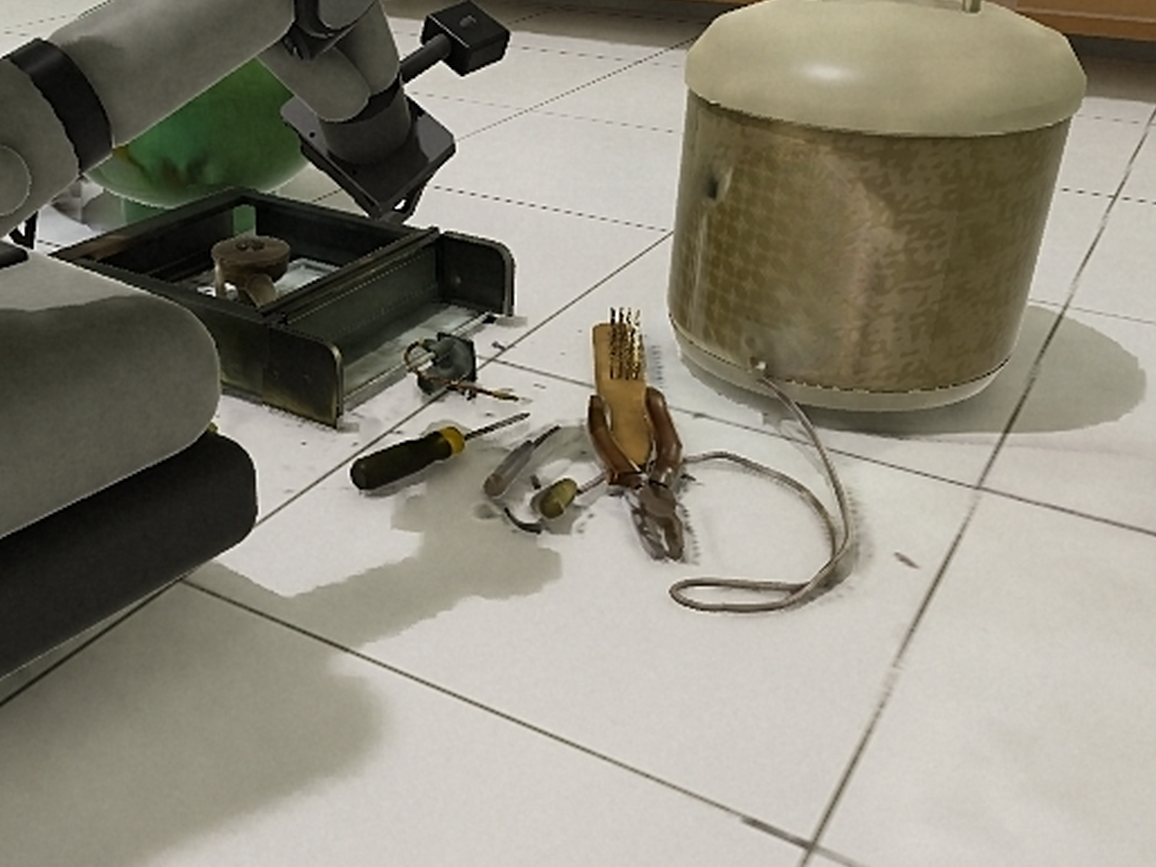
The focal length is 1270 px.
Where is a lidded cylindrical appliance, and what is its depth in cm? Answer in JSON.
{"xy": [833, 176], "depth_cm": 89.0}
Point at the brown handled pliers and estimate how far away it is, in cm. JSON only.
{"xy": [654, 488], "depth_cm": 87.6}
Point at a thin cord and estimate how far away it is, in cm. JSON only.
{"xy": [831, 564], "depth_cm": 79.1}
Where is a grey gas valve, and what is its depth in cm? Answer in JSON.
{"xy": [447, 356], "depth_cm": 103.3}
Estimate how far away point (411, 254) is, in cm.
114.7
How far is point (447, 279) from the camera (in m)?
1.190
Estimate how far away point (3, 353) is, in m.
0.614
